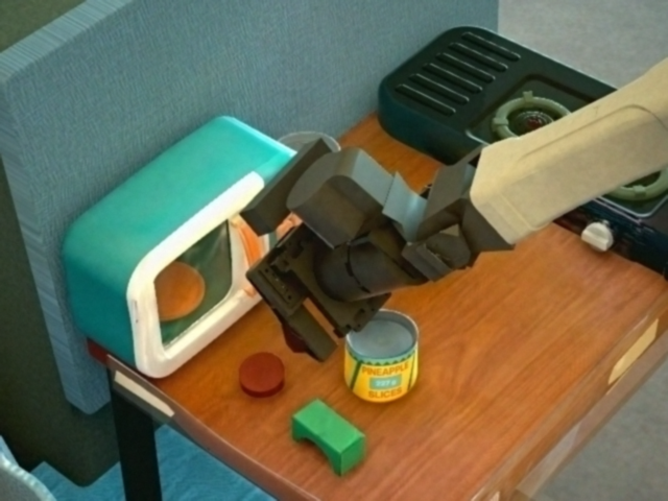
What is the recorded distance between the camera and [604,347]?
4.844 ft

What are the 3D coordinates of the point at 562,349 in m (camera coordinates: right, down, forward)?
(0.209, 0.090, 1.475)

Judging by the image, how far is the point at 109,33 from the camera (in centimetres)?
133.1

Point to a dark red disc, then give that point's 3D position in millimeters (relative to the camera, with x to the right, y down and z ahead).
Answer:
(264,374), at (-62, 110, 1433)

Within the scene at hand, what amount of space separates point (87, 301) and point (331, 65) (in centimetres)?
38.0

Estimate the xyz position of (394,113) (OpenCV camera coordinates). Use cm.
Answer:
(6.2, -14.2, 166.9)

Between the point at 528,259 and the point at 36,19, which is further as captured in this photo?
the point at 528,259

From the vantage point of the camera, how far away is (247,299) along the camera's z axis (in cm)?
149.1

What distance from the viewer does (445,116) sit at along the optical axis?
1.651 metres

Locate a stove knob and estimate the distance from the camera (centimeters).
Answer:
(604, 239), 154.7 centimeters

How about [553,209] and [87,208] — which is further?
[87,208]

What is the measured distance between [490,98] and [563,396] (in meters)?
0.375

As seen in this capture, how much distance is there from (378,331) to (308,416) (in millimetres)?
107

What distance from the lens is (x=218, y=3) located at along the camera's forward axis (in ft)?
4.690

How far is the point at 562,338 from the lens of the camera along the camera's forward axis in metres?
1.484

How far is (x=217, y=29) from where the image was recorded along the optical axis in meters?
1.446

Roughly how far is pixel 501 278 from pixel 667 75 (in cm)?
47.3

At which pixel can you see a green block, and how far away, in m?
(330, 426), 1.368 m

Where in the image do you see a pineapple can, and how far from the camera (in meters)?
(391, 361), 1.392 meters

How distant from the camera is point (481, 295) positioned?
152.4 centimetres

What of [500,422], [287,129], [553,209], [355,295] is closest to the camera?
[553,209]
